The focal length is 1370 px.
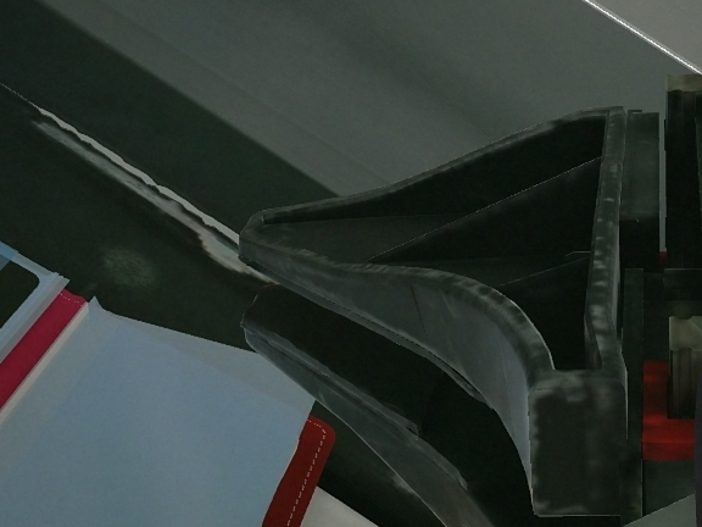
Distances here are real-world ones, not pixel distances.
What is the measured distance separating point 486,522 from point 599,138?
8.0cm

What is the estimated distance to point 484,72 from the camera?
64.2cm

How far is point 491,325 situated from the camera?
0.674 feet

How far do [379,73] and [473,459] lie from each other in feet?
1.17

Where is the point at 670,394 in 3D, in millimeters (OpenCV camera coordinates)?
(43, 17, 183)

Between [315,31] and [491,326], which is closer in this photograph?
[491,326]

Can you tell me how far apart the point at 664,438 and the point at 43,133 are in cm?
27.4

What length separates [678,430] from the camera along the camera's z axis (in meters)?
0.18

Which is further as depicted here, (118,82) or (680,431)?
(118,82)

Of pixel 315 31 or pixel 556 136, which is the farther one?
pixel 315 31

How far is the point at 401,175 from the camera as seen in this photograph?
51.1 cm

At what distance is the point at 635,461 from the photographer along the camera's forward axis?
0.593ft

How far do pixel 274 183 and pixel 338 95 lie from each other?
3.69 inches

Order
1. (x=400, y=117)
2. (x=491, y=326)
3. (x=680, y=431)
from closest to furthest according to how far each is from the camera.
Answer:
(x=680, y=431) → (x=491, y=326) → (x=400, y=117)

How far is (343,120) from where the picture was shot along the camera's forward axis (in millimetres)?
524

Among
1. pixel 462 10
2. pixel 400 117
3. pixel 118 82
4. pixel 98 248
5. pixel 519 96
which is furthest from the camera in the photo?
pixel 462 10

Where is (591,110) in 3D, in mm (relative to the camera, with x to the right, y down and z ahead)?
(46, -29, 263)

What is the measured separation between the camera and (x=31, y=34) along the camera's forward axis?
1.492 ft

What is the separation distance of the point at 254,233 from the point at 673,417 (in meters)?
0.12

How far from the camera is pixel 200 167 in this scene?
44.1 centimetres

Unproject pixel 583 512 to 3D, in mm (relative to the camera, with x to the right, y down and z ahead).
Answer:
(32, 34, 187)

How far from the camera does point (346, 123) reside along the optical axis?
523mm

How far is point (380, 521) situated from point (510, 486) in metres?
0.12
